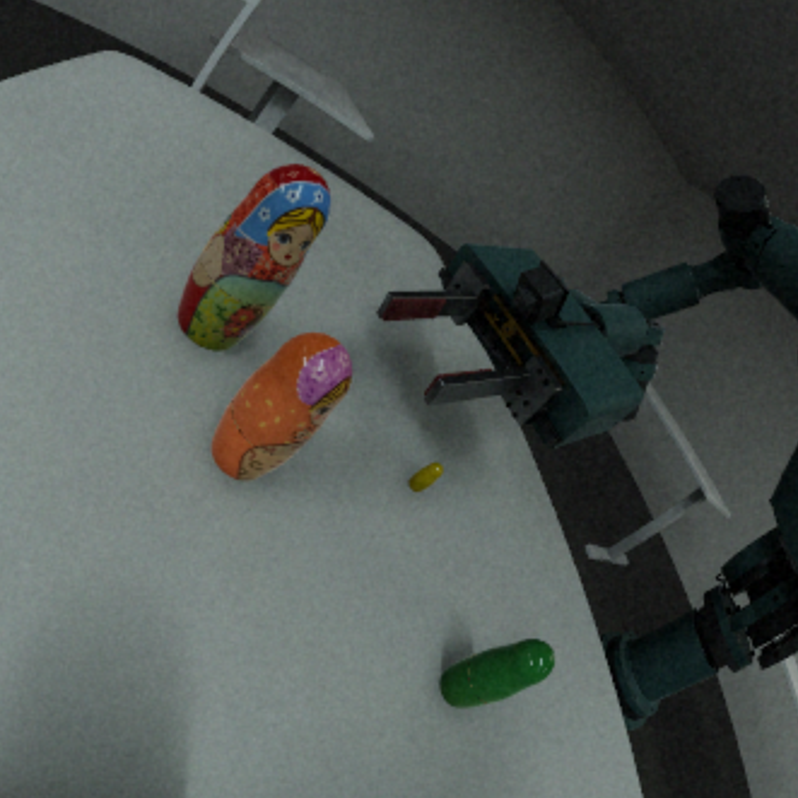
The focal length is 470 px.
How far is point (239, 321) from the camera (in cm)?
26.6
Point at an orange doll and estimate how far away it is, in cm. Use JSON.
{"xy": [319, 374], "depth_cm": 19.0}
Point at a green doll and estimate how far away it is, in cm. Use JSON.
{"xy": [514, 673], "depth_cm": 18.2}
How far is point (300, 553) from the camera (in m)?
0.226
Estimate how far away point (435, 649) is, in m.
0.230
